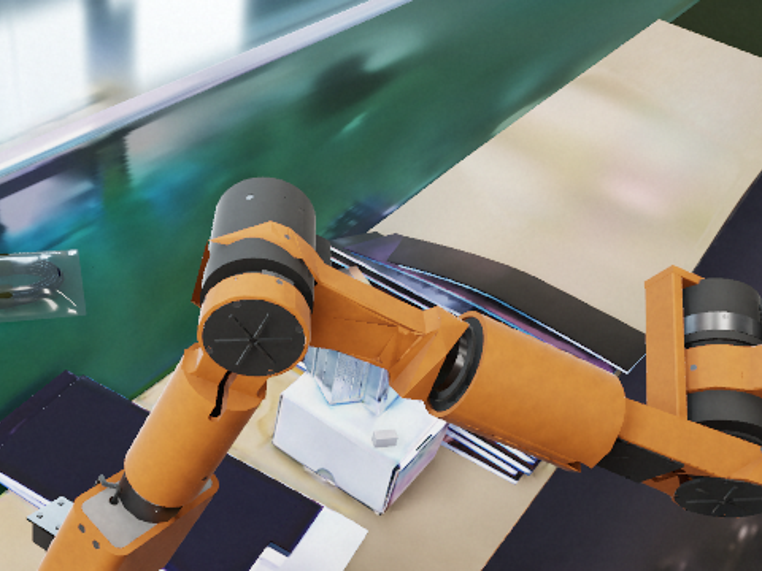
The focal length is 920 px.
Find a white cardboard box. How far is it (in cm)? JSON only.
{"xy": [342, 432], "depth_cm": 81.4}
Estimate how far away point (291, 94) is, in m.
1.43
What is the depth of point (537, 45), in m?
1.70
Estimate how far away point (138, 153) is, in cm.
124.5
